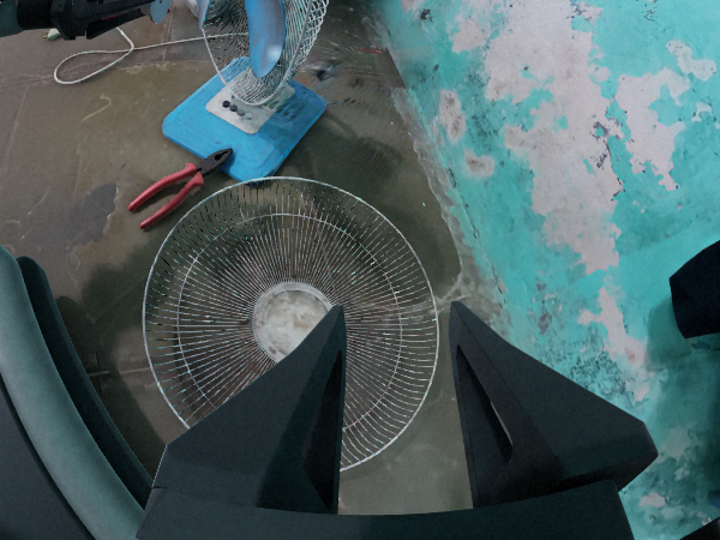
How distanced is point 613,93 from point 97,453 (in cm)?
75.1

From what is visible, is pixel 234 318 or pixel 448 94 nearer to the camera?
pixel 234 318

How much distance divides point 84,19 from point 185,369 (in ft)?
1.373

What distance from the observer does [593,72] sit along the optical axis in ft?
1.307

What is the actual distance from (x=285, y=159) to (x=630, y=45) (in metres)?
0.594

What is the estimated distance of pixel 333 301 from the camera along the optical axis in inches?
21.71

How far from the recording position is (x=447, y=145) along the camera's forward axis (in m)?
0.733

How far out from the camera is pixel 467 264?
67.9 centimetres

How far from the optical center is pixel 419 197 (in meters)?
0.695

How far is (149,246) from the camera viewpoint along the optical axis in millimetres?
470

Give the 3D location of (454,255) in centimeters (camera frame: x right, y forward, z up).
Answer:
(18.1, 67.5, 2.8)

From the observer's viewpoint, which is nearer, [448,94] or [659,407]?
[659,407]

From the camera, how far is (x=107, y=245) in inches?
17.43

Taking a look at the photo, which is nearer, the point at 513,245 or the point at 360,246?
the point at 360,246

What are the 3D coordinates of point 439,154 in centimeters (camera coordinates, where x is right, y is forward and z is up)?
(17.5, 75.6, 25.7)

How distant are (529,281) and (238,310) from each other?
1.595 ft

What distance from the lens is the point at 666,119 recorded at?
31.8 centimetres
